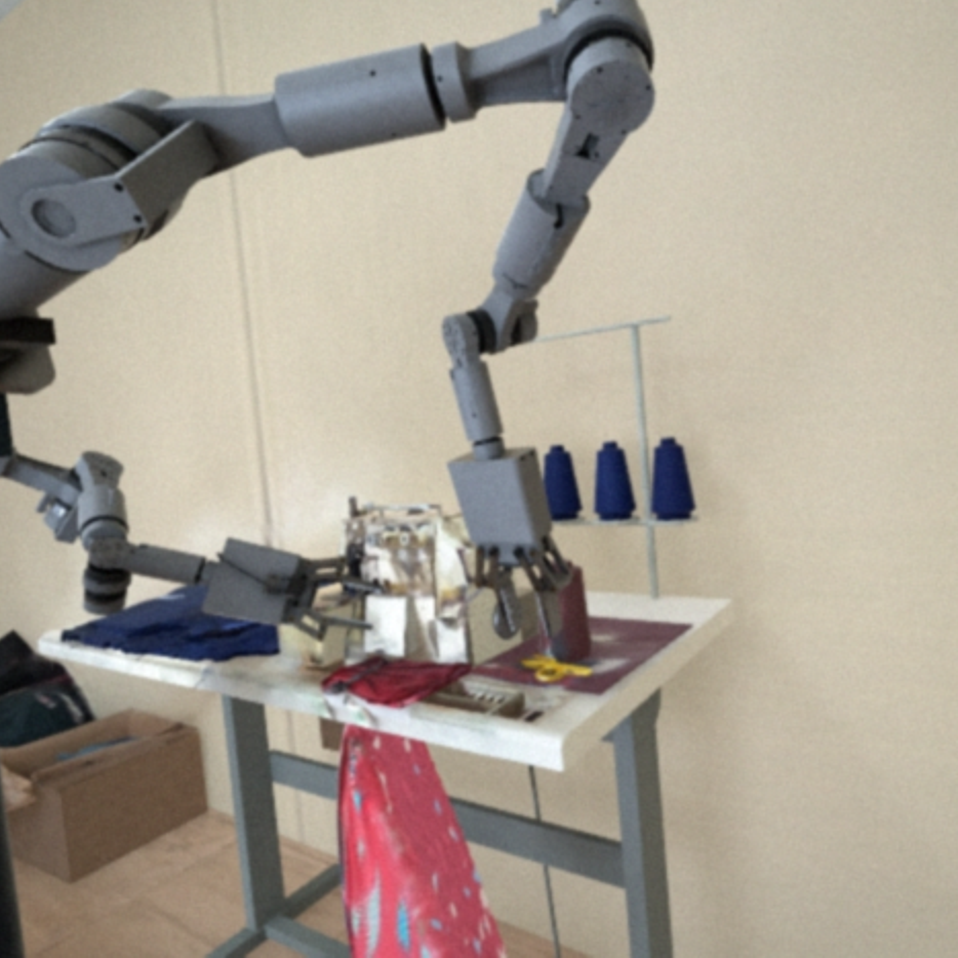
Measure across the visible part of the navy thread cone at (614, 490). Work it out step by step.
Physical size ~ 13.8 cm
Edge pixels: (614, 441), (614, 521)
Apparent size = 521 - 441 = 80 px
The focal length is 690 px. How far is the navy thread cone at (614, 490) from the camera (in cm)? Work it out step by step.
Distance = focal length * physical size / apparent size = 690 * 13.8 / 80 = 119.0 cm
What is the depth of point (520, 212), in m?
0.57
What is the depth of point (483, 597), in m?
0.93
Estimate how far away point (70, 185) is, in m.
0.42
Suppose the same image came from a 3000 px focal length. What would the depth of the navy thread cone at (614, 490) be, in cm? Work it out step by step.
Distance = focal length * physical size / apparent size = 3000 * 13.8 / 80 = 517.5 cm
